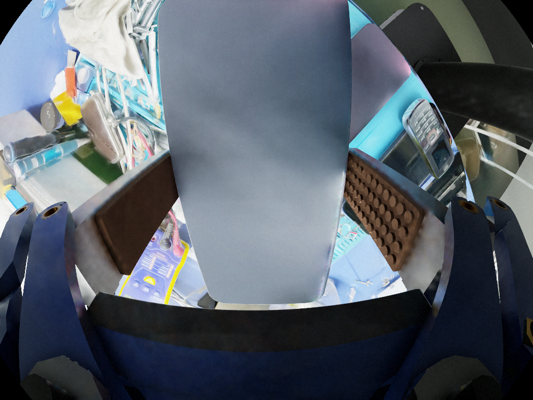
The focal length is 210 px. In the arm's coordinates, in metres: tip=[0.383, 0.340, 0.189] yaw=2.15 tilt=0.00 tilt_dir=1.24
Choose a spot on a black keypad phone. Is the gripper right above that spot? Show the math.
Black keypad phone: pixel (422, 130)
Where the gripper would land: (259, 126)
Gap right in the image ≈ 0.174 m
Gap up in the image ≈ 0.014 m
Image right, in the arm's axes = (cos(yaw), sin(yaw)) = (cos(2.15), sin(2.15)) = (-0.547, 0.837)
Image up, in the arm's axes = (-sin(yaw), cos(yaw)) = (-0.837, -0.547)
Move = gap right × image right + gap up × image up = 0.174 × (-0.547, 0.837) + 0.014 × (-0.837, -0.547) = (-0.107, 0.138) m
New position = tip + move = (0.383, 0.340) + (-0.107, 0.138) = (0.276, 0.478) m
Distance to move = √((-0.107)² + 0.138²) = 0.175 m
Lined up (within 0.02 m)? 0.175 ≥ 0.02, so no
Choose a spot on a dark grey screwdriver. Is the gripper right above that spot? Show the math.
Dark grey screwdriver: pixel (43, 142)
Where the gripper would land: (259, 126)
Gap right in the image ≈ -0.205 m
Gap up in the image ≈ 0.025 m, after correcting for the viewing angle (in raw pixels, the point is below the landing spot)
Image right, in the arm's axes = (cos(yaw), sin(yaw)) = (cos(2.15), sin(2.15)) = (-0.547, 0.837)
Image up, in the arm's axes = (-sin(yaw), cos(yaw)) = (-0.837, -0.547)
Move = gap right × image right + gap up × image up = -0.205 × (-0.547, 0.837) + 0.025 × (-0.837, -0.547) = (0.091, -0.185) m
New position = tip + move = (0.383, 0.340) + (0.091, -0.185) = (0.474, 0.155) m
Distance to move = √(0.091² + (-0.185)²) = 0.206 m
Lined up (within 0.02 m)? 0.206 ≥ 0.02, so no
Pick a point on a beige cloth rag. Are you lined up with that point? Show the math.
Beige cloth rag: pixel (104, 46)
Where the gripper would land: (259, 126)
Gap right in the image ≈ -0.145 m
Gap up in the image ≈ 0.101 m
Image right, in the arm's axes = (cos(yaw), sin(yaw)) = (cos(2.15), sin(2.15)) = (-0.547, 0.837)
Image up, in the arm's axes = (-sin(yaw), cos(yaw)) = (-0.837, -0.547)
Move = gap right × image right + gap up × image up = -0.145 × (-0.547, 0.837) + 0.101 × (-0.837, -0.547) = (-0.005, -0.177) m
New position = tip + move = (0.383, 0.340) + (-0.005, -0.177) = (0.378, 0.163) m
Distance to move = √((-0.005)² + (-0.177)²) = 0.177 m
Lined up (within 0.02 m)? 0.177 ≥ 0.02, so no
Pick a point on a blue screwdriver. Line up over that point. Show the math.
Blue screwdriver: pixel (49, 152)
Where the gripper would land: (259, 126)
Gap right in the image ≈ -0.189 m
Gap up in the image ≈ 0.015 m, after correcting for the viewing angle (in raw pixels, the point is below the landing spot)
Image right, in the arm's axes = (cos(yaw), sin(yaw)) = (cos(2.15), sin(2.15)) = (-0.547, 0.837)
Image up, in the arm's axes = (-sin(yaw), cos(yaw)) = (-0.837, -0.547)
Move = gap right × image right + gap up × image up = -0.189 × (-0.547, 0.837) + 0.015 × (-0.837, -0.547) = (0.091, -0.166) m
New position = tip + move = (0.383, 0.340) + (0.091, -0.166) = (0.474, 0.174) m
Distance to move = √(0.091² + (-0.166)²) = 0.189 m
Lined up already (within 0.02 m)? 0.189 ≥ 0.02, so no
